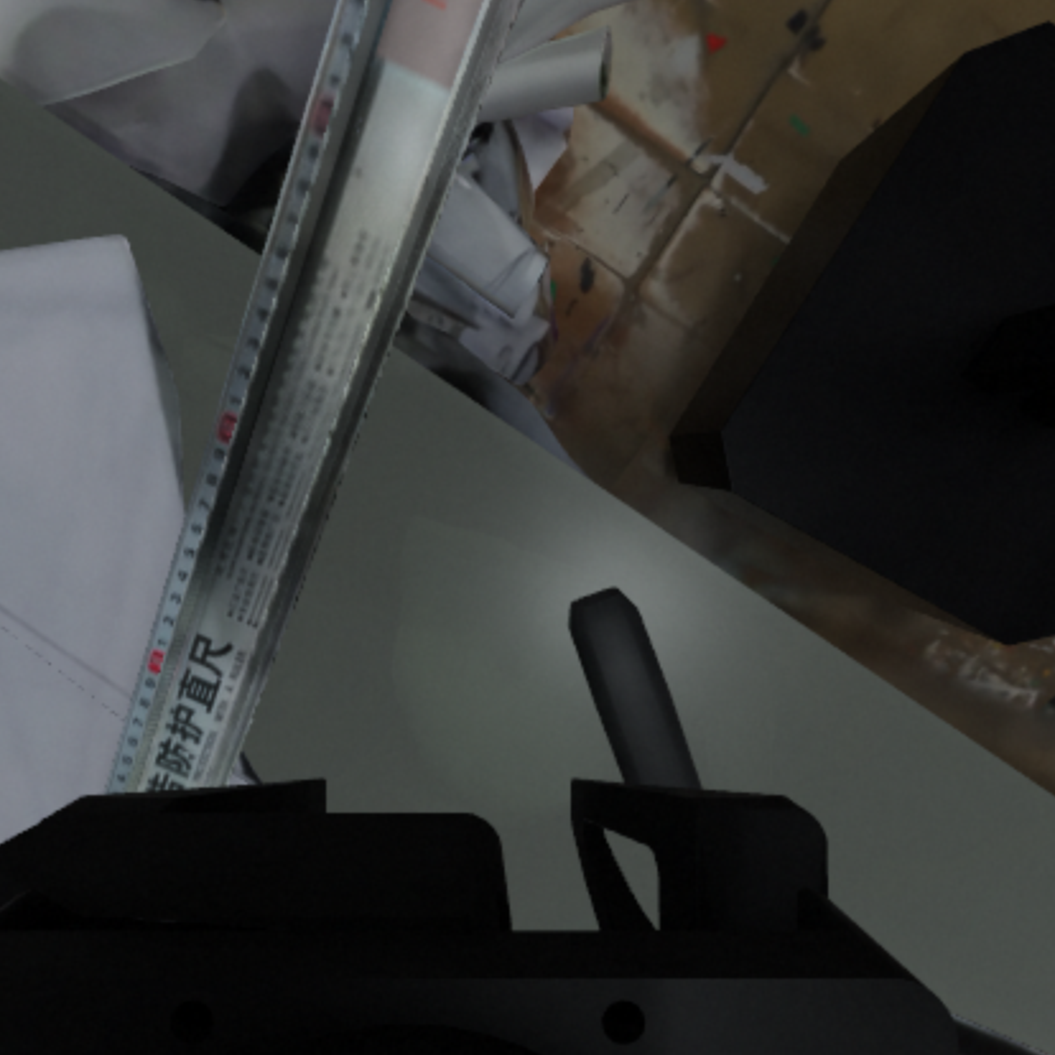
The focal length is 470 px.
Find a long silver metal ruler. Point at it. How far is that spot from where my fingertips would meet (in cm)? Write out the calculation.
Where the fingertips would meet: pixel (448, 804), depth ≈ 14.5 cm
Long silver metal ruler: pixel (378, 108), depth ≈ 14.4 cm
Forward = object depth - fingertip depth = 14.4 - 14.5 = -0.1 cm
Right of the fingertips ≈ -2.1 cm
Down from the fingertips ≈ -21.2 cm
Distance = √(forward² + right² + down²) = √((-0.1)² + (-2.1)² + (-21.2)²) = 21.3 cm
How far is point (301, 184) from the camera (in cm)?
15.0
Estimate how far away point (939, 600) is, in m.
0.69
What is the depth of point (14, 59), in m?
0.23
